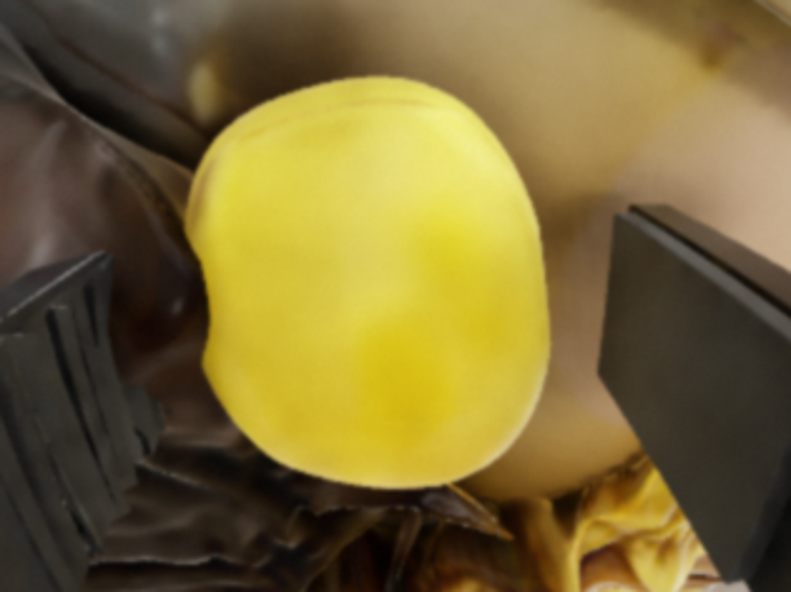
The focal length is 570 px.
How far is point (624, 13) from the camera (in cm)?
7.1
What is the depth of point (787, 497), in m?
0.042
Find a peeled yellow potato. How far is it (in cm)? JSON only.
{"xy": [423, 239], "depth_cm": 6.2}
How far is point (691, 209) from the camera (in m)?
0.092
